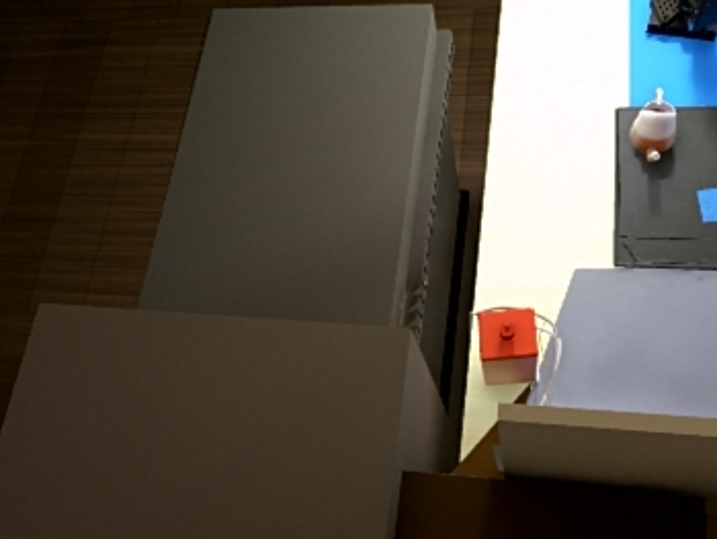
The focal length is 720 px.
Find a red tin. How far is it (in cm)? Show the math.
Pixel: (509, 337)
Edge pixels: (479, 349), (538, 344)
Apparent size = √((538 - 479)² + (349 - 344)²) = 59 px
True size ≈ 6.9 cm
Depth = focal length · true size / apparent size = 720 · 6.9 / 59 = 84.2 cm
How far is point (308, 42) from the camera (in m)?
1.060
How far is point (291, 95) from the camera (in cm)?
103.1
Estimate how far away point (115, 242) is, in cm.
202.8
